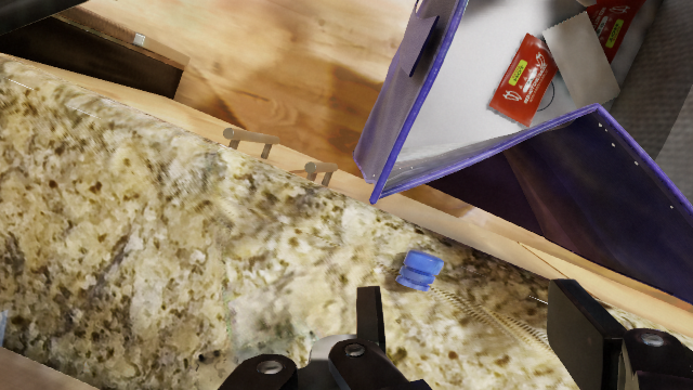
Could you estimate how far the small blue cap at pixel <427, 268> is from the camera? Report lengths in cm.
~33.0cm
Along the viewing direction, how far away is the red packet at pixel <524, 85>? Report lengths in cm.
~51.8cm
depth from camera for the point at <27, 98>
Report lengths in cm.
~37.4cm
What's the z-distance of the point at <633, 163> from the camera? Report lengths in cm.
~22.9cm
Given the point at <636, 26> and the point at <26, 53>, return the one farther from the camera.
the point at <26, 53>
